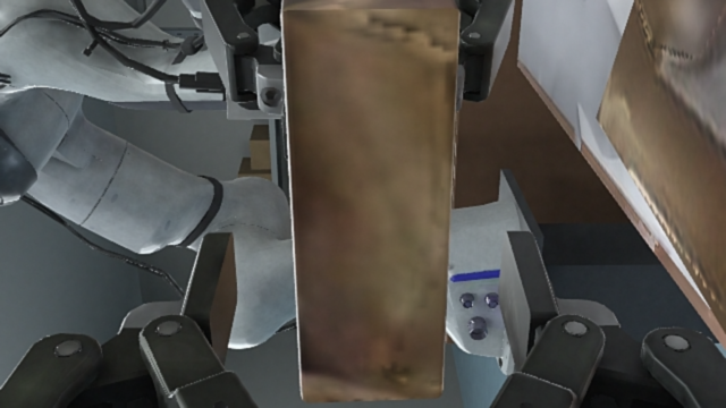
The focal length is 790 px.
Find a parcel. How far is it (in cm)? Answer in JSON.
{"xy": [339, 82], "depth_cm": 20.2}
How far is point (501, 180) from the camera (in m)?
1.048
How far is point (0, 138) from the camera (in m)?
0.718
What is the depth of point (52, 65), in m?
0.616
